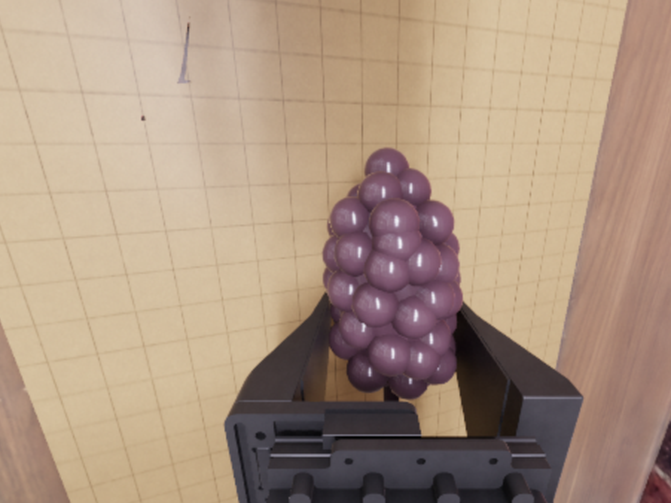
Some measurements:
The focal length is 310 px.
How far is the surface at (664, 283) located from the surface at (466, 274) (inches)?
11.3 inches.
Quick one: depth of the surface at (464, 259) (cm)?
25.5 centimetres.
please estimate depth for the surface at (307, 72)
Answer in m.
0.190 metres.
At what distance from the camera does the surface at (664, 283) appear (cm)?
33.0 centimetres.
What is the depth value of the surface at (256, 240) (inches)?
8.4 inches.
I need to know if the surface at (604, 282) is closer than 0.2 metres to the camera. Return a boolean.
False
